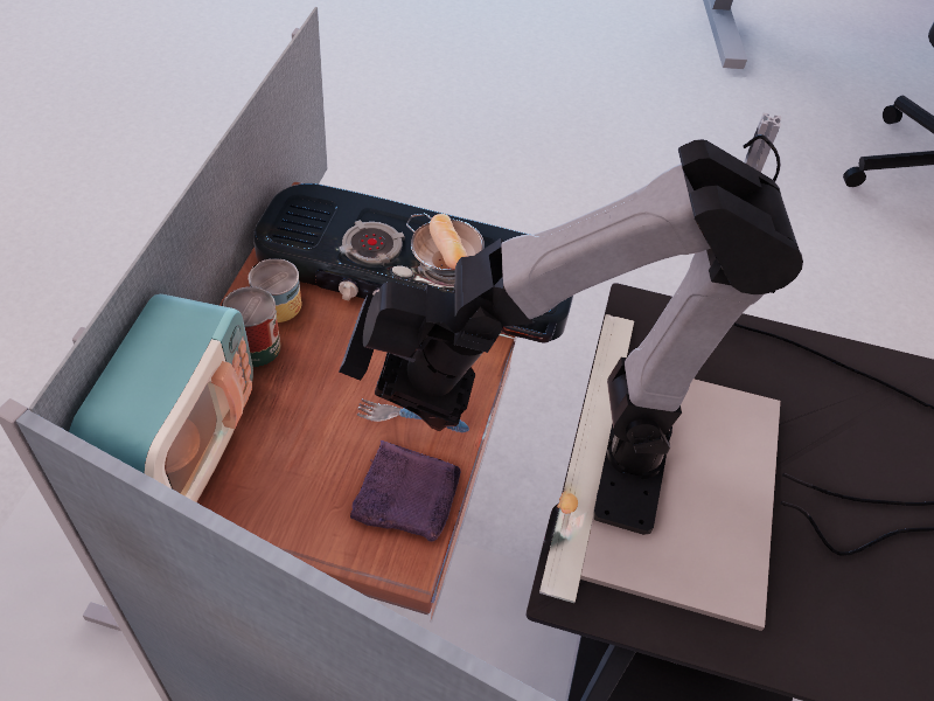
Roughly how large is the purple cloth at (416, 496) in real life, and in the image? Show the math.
Physical size ≈ 10.6 cm
Edges: (364, 479), (450, 507)
Apparent size = √((450 - 364)² + (507 - 479)²) = 90 px
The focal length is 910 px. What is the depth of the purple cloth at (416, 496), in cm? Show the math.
Depth = focal length × physical size / apparent size = 910 × 10.6 / 90 = 107.2 cm
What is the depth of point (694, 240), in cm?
77.3
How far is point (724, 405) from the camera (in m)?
1.16
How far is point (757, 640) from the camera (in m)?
0.98
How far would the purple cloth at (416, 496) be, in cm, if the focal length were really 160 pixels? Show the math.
Depth = focal length × physical size / apparent size = 160 × 10.6 / 90 = 18.8 cm
